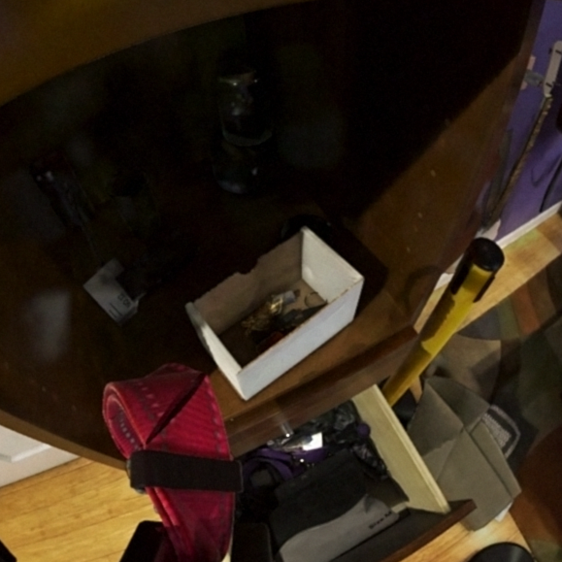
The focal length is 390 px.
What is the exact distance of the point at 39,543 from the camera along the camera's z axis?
110.4 cm

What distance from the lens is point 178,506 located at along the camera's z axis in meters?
0.064

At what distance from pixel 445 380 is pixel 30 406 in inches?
51.18

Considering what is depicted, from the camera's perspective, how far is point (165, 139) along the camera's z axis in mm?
516

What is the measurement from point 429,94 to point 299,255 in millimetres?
217

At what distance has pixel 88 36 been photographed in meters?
0.063

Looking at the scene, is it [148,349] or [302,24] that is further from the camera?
[148,349]

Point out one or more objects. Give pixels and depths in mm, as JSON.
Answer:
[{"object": "pink collar", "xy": [191, 491], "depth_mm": 71}, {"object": "jar", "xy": [234, 82], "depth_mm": 413}, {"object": "white open box", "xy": [217, 311], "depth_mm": 378}, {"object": "grey black pouch", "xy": [300, 547], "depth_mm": 468}]

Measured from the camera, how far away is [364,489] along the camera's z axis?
0.520 metres

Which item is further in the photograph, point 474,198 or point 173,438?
point 474,198

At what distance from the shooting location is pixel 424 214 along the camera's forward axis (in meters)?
0.313

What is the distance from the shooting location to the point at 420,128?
10.52 inches

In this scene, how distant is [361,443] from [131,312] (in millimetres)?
418

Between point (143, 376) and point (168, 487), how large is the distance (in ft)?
1.151

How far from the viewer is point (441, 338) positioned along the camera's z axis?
0.754 meters

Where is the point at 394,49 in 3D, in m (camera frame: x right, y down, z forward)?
(0.088, -0.171, 0.246)

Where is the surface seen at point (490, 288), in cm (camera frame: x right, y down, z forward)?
(102.4, 3.2, 170.4)

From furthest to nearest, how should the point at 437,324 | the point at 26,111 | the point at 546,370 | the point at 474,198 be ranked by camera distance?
1. the point at 546,370
2. the point at 437,324
3. the point at 26,111
4. the point at 474,198
